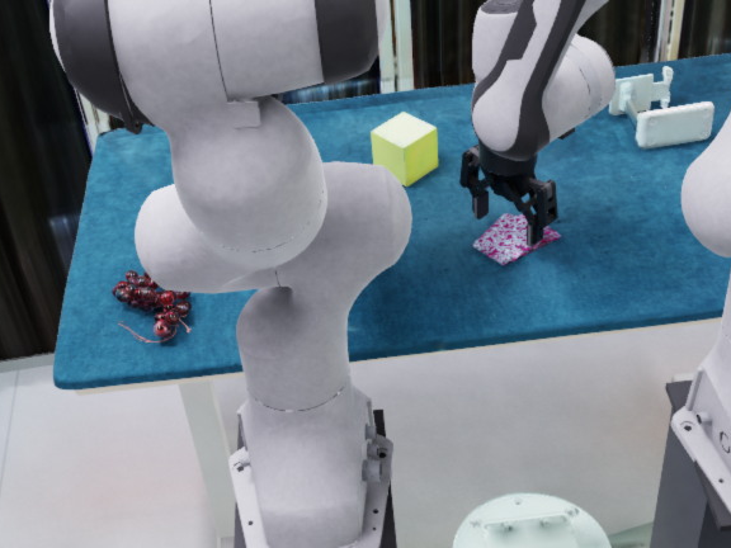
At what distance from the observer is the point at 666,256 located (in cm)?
145.7

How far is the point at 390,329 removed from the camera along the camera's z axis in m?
1.39

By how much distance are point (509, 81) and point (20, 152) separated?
1186 millimetres

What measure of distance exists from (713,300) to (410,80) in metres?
0.96

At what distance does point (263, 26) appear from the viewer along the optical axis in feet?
2.19

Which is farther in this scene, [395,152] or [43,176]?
[43,176]

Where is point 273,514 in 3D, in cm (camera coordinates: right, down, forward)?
(-9.3, 24.4, 110.6)

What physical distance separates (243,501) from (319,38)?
650 mm

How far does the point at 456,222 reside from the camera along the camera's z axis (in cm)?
154.6

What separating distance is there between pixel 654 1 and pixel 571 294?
3.263ft

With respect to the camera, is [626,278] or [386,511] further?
[626,278]

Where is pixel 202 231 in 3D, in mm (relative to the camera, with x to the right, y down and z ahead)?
(-121, -31, 804)

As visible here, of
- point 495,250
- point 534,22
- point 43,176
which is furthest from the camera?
point 43,176

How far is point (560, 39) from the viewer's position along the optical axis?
1.10m

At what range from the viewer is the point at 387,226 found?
97.4 centimetres

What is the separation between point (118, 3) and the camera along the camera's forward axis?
2.186 ft

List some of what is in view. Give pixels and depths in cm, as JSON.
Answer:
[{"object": "white phone stand", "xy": [650, 133], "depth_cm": 162.5}, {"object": "yellow cube", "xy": [411, 156], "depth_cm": 159.3}]

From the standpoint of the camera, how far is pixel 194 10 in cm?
66.3
